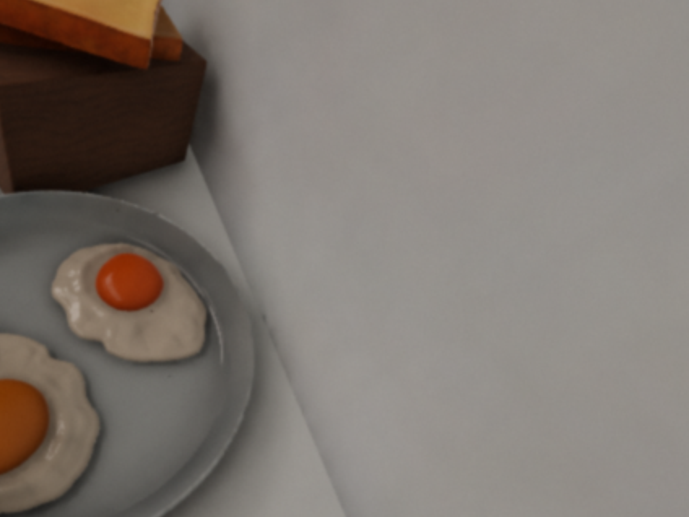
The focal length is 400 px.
Prompt: Work out how far point (623, 399) is from the camera's viewpoint. Measure in millimetres. Digits only.
Response: 112

Prompt: How far into the scene is the grey plate at pixel (142, 405), counting from the camera, in millimetres? Digits only.
Response: 166

Prompt: What's the distance between the grey plate at pixel (142, 405) and point (571, 197), in millimetres? Digits only.
Response: 179

Prompt: For this image, is point (251, 428) less than 100 millimeters away from the camera?
Response: No

Prompt: Say how far point (525, 413) is from point (623, 399). Measure in millimetres. Digits only.
Response: 24

